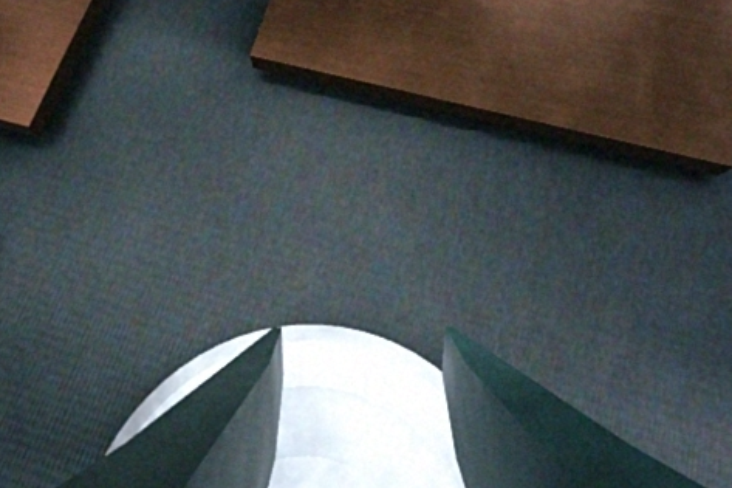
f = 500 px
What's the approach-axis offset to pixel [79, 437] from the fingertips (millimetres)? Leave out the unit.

28

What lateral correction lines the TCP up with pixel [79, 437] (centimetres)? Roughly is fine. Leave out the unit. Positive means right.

-7

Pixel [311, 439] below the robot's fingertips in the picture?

yes

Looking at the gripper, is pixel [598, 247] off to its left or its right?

right

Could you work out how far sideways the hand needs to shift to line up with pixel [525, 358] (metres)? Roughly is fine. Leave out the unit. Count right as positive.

0.05

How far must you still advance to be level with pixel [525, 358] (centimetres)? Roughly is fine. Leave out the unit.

4

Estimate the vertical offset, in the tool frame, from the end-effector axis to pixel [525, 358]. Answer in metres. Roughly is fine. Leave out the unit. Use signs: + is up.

-0.03

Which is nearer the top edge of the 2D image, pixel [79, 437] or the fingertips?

the fingertips

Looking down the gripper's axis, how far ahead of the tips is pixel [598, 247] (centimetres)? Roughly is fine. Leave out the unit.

6

